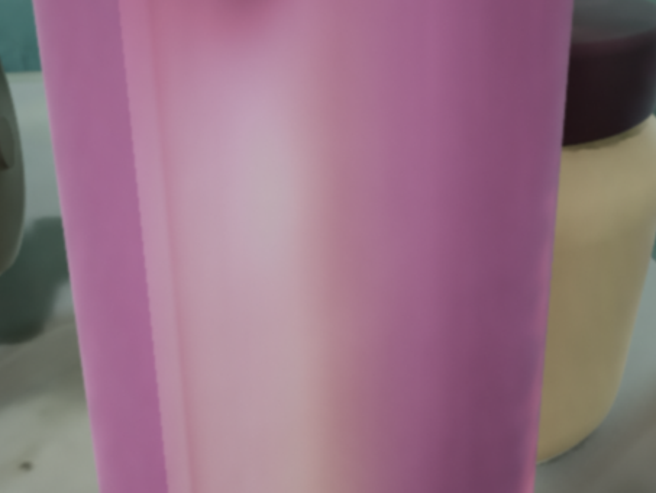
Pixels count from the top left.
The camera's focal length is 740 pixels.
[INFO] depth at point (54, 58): 6.9cm
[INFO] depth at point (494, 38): 6.2cm
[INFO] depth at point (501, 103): 6.5cm
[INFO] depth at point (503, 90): 6.5cm
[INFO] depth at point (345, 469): 7.5cm
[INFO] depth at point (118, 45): 6.2cm
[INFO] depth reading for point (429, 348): 7.2cm
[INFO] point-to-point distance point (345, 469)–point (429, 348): 1.6cm
